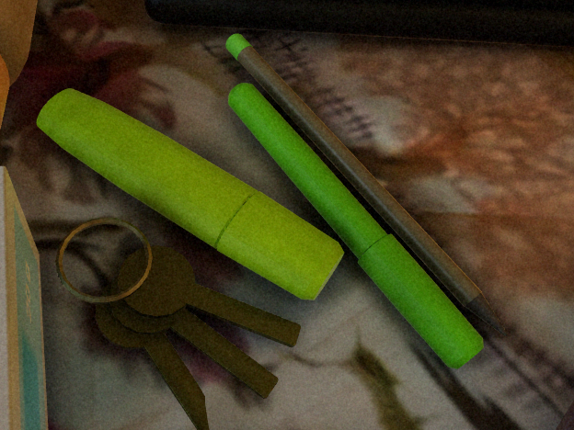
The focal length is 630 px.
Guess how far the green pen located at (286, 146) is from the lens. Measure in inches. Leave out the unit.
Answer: 8.1
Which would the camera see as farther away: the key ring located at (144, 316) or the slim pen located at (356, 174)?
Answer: slim pen
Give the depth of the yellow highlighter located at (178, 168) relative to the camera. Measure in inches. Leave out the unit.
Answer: 7.5
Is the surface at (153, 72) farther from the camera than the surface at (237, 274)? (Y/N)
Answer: Y.
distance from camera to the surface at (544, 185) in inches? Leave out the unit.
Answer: 9.1
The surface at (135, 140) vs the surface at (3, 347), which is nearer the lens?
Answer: surface at (3, 347)
